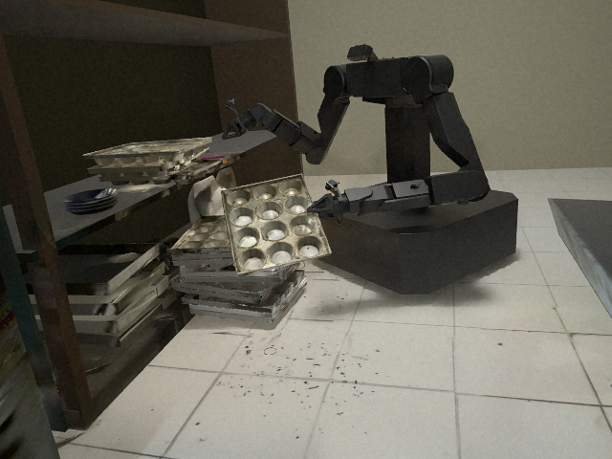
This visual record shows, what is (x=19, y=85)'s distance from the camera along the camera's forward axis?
1.48m

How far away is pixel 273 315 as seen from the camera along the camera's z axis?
1.46 meters

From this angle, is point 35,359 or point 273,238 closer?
point 35,359

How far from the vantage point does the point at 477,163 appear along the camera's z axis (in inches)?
55.59

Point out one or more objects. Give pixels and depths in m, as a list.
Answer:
- silver muffin tin (277,235): 1.397 m

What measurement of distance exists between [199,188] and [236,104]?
1.08m

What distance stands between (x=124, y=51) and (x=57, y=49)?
38.2 cm

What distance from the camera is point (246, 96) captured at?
9.062 ft

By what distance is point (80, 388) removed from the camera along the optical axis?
108.5 centimetres

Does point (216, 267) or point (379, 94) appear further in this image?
point (379, 94)

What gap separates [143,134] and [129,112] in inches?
4.92

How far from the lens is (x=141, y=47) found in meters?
2.09

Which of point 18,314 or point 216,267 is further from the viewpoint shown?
point 216,267

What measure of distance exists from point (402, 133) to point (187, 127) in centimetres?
121.7

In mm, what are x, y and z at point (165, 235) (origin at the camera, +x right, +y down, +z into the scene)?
(-670, 30, 2275)

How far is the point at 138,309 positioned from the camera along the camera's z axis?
1.33 metres

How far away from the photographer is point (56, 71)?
1628 mm

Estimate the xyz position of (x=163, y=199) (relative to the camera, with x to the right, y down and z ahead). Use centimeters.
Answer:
(-67.7, -14.3, 225.2)
